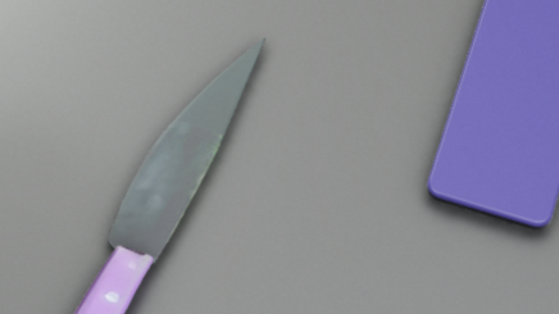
Relative to the camera, the knife at (133, 240) sits at a depth of 1.18 m.
Looking through the camera, the purple phone at (495, 148) is about 1.22 m away.
The z-distance from the camera to pixel (480, 48) is 1.25 m.
As the crow flies, the knife at (133, 240) to the purple phone at (495, 148) is 0.22 m.
From where the picture was taken, pixel (516, 189) is about 1.20 m away.
Looking through the camera, pixel (499, 181) is about 1.21 m away.
From the viewpoint of this photo, pixel (489, 192) is 1.20 m away.
